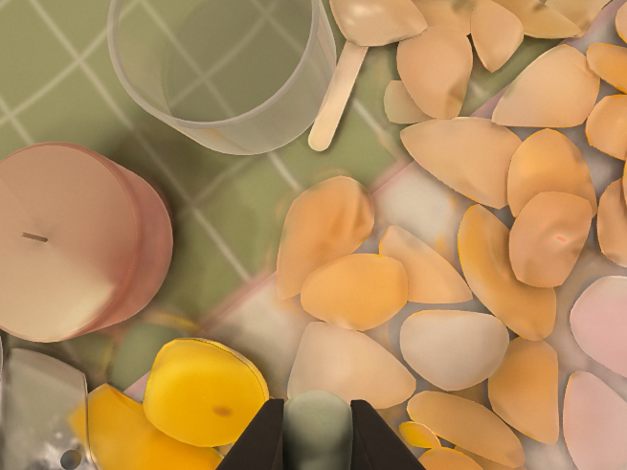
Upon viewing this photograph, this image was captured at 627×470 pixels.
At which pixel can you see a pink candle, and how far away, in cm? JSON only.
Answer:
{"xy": [85, 255], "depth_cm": 21.8}

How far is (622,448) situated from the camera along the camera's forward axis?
219mm

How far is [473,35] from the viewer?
233mm

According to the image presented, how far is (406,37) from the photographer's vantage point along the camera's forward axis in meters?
0.236

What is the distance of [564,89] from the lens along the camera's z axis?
8.95 inches

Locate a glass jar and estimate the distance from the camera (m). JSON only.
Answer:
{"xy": [244, 74], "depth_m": 0.251}

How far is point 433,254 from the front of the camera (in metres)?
0.233

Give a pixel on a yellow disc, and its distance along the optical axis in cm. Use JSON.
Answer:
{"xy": [202, 395], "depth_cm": 22.9}

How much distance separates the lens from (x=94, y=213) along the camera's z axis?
218 mm

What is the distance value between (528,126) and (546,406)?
10.4 cm

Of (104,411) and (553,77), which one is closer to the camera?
(553,77)

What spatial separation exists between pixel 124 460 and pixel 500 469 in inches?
5.88

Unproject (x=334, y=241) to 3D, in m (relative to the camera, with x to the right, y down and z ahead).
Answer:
(0.008, 0.003, 0.241)

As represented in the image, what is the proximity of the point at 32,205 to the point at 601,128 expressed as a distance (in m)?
0.214

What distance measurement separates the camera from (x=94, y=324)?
0.217 metres

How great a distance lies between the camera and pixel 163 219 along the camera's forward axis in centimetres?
24.3

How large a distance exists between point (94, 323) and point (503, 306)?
0.495ft

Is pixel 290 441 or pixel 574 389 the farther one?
pixel 574 389

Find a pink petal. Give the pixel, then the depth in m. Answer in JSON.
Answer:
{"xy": [588, 422], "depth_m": 0.221}

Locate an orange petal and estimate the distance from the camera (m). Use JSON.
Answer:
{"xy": [560, 236], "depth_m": 0.224}

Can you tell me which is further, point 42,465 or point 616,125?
point 42,465

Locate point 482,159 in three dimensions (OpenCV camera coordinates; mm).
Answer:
(65, -29, 231)
